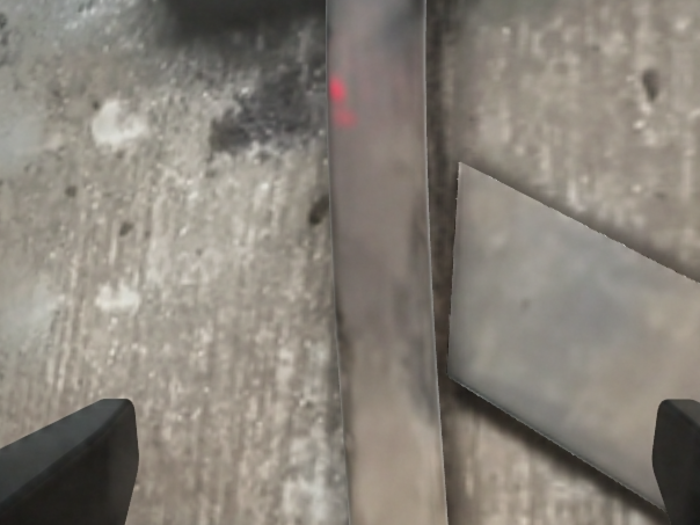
How far does the wooden mallet @ [389, 440] lie from the point of view of this shot? Measure in metres. Digits only.
Answer: 0.300
Which is closer: the surface at [20, 472], the surface at [362, 15]?
Answer: surface at [20, 472]
Using depth, how far is the surface at [362, 15] from the wooden mallet @ [389, 440]? Measure in metres. Digits only.
Answer: 0.147
Let me know the depth of the surface at [620, 316]. Measure in metres. Digits only.
Answer: 0.297
Distance of the surface at [413, 425] from the lens? Measure in metres. Digits only.
Answer: 0.298
Give the depth of the surface at [554, 278] relative to the camera. Measure in metres. Digits only.
Answer: 0.306
The surface at [359, 281] — depth? Measure in metres. Digits only.
Answer: 0.306
Does the gap between the lens and the surface at [489, 194] exceed 0.1 m?
Answer: Yes
